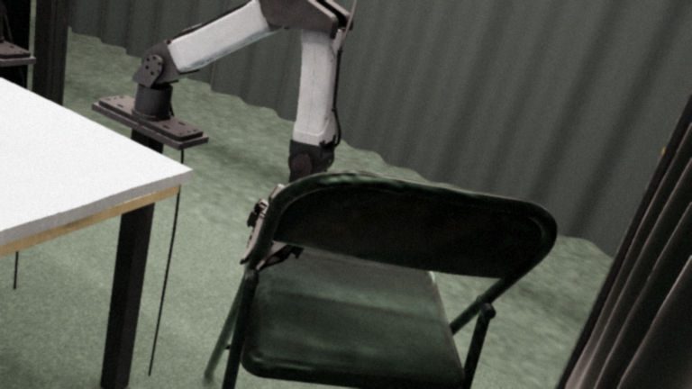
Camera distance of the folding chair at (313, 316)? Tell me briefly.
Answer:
Relative to the camera, the folding chair at (313, 316) sits at a depth of 1.09 m.
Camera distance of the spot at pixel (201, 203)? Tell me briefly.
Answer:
Relative to the camera, the spot at pixel (201, 203) sits at a depth of 2.31 m.
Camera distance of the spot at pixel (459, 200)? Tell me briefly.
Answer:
Relative to the camera, the spot at pixel (459, 200) sits at a depth of 0.80 m.
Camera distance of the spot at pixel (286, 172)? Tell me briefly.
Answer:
Relative to the camera, the spot at pixel (286, 172) sits at a depth of 2.77 m.
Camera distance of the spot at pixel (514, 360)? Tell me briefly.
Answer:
Relative to the camera, the spot at pixel (514, 360) sits at a depth of 1.89 m.
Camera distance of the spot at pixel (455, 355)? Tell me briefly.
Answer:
Relative to the camera, the spot at pixel (455, 355) sits at a depth of 1.12 m.
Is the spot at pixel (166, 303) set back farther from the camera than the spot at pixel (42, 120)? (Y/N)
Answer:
Y
